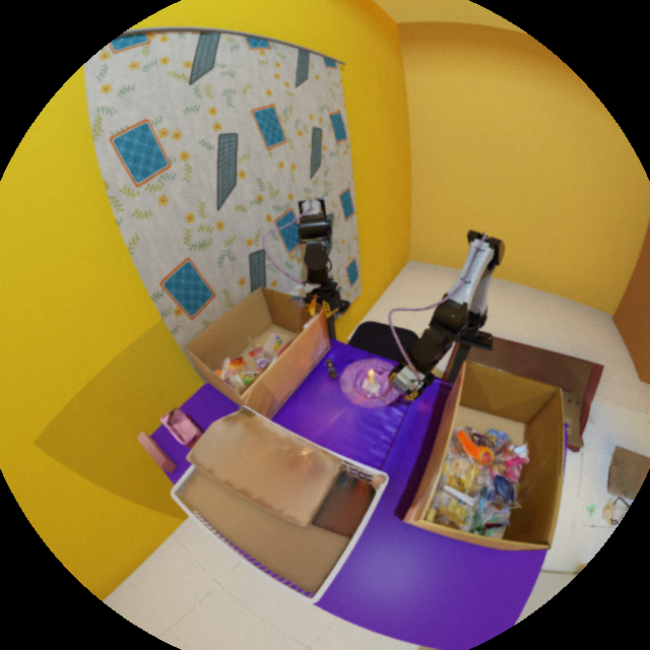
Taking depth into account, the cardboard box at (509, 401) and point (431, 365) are twenty-eight centimetres apart.
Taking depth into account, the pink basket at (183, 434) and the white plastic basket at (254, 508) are thirty-four centimetres apart.
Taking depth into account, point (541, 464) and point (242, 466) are sixty-nine centimetres apart.
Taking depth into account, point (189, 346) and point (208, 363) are eleven centimetres apart.
